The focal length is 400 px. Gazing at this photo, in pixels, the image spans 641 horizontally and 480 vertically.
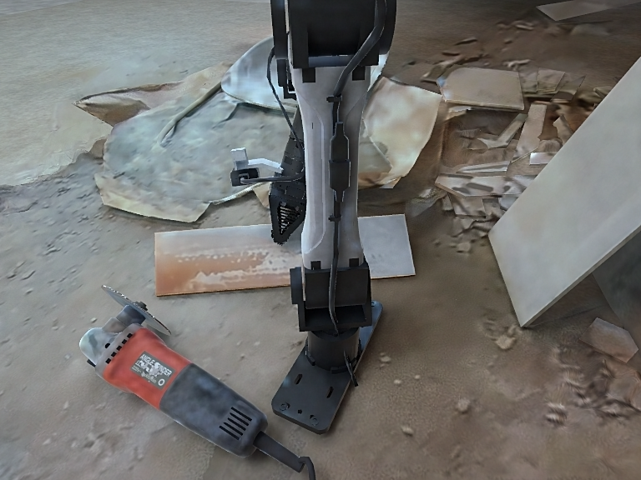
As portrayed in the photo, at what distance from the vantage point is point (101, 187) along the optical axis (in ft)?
2.578

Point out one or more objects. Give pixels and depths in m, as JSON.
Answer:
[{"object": "beige rectangular slab", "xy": [569, 222], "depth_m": 0.528}]

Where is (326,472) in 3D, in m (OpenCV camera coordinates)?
(0.006, 0.237, 0.408)

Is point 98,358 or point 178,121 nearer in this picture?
point 98,358

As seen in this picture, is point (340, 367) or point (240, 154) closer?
point (340, 367)

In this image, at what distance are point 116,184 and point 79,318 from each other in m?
0.334

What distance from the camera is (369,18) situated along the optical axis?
29.2 centimetres

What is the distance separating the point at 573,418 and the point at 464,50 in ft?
5.210

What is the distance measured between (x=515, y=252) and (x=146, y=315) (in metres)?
0.527

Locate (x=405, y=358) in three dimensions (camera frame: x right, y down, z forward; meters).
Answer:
(0.108, 0.151, 0.511)

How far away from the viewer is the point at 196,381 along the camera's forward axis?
1.385 feet

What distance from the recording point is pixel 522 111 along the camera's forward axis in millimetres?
1130

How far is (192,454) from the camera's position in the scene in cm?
42.3

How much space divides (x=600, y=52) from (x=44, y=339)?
6.705ft

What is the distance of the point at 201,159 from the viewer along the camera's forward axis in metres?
0.909

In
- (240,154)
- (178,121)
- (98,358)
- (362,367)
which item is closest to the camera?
(98,358)

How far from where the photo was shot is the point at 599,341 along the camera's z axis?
0.520 metres

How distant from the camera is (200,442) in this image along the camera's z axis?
432 millimetres
